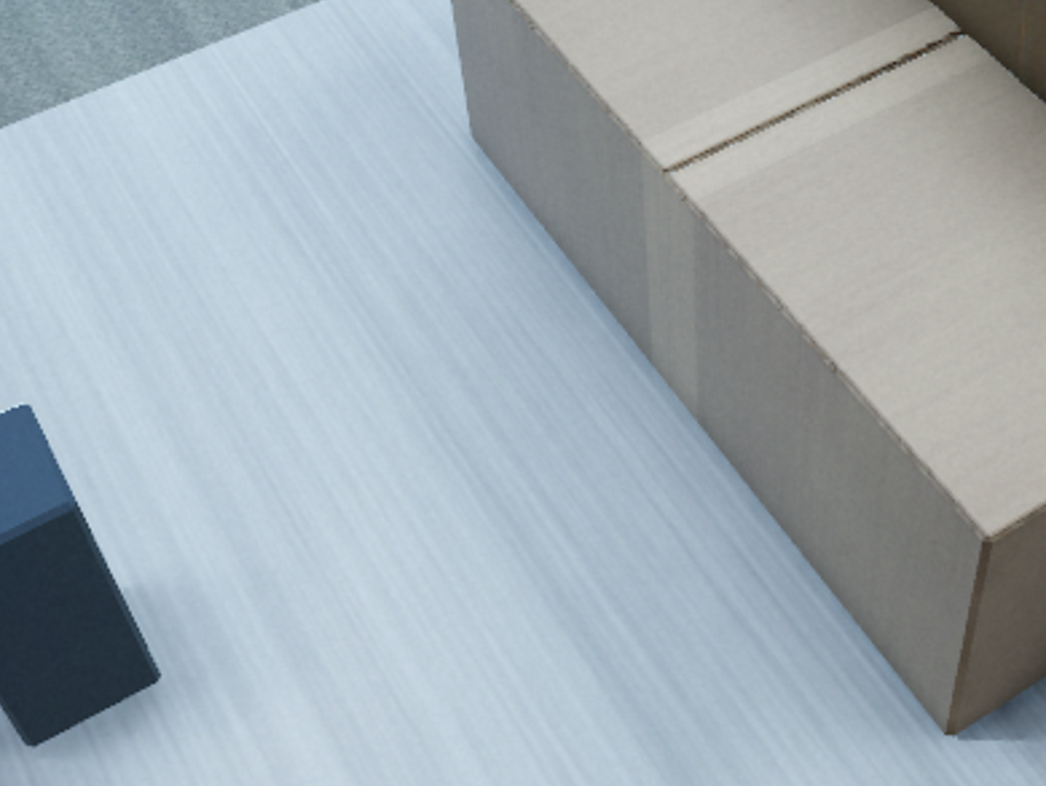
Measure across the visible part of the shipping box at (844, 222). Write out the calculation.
Real size ~ 25.5 cm
Edge pixels: (657, 371), (1021, 83)
Apparent size = sqrt((1021 - 657)**2 + (371 - 83)**2) = 464 px
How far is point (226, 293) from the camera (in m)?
1.058
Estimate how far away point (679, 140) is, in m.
0.880
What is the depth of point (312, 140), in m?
1.143
